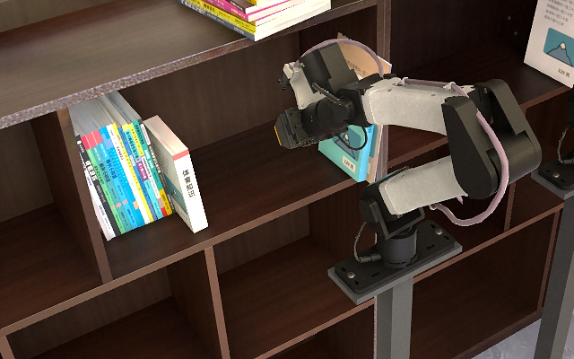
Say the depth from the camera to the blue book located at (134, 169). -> Around 1.46 m
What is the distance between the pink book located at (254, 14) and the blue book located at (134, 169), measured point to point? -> Around 0.38 m
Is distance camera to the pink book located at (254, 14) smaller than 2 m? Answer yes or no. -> Yes
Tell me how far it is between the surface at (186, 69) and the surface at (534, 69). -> Around 0.86 m
